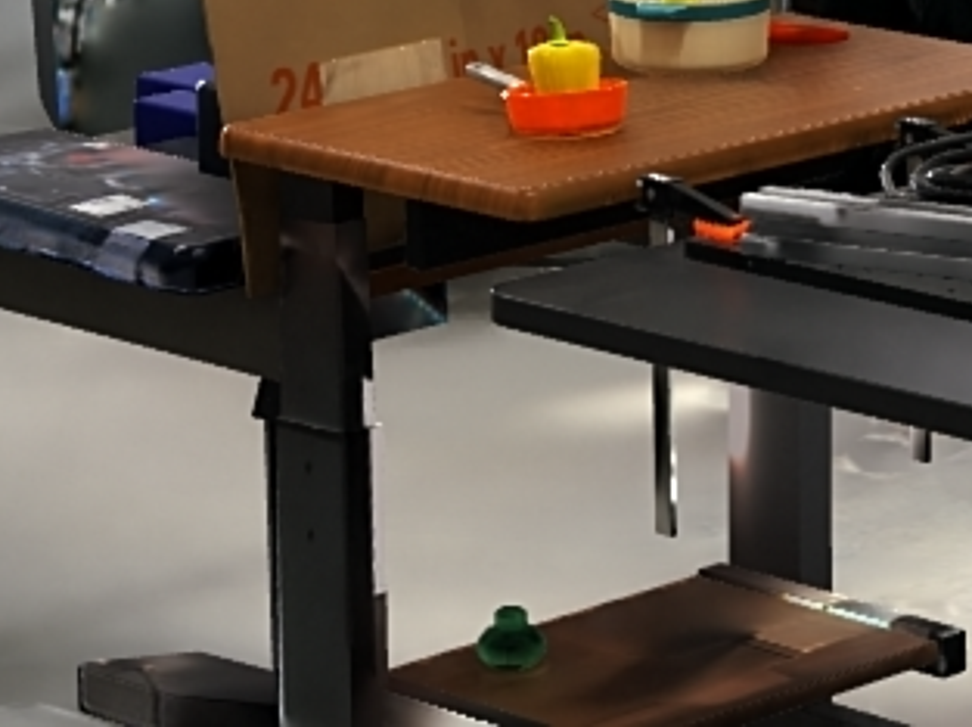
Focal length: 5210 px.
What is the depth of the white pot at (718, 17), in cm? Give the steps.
Physical size: about 11.9 cm
Opposite edges: (611, 23), (770, 23)
Size in pixels = 770 - 611 = 159 px
Distance from the camera = focal length * physical size / size in pixels = 5210 * 11.9 / 159 = 389.9 cm
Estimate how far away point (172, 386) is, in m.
5.387
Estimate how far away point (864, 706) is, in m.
4.337
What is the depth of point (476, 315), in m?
5.676
